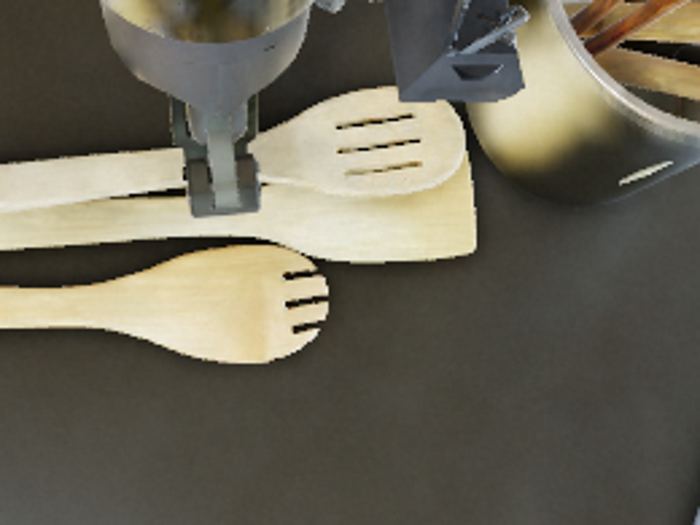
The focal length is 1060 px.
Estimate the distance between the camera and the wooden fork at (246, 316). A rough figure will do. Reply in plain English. 53 centimeters, roughly.
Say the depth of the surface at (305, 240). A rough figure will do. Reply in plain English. I'd estimate 54 centimeters.
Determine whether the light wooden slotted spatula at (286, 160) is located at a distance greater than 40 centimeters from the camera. Yes.
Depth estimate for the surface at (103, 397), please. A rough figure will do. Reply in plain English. Roughly 52 centimeters.
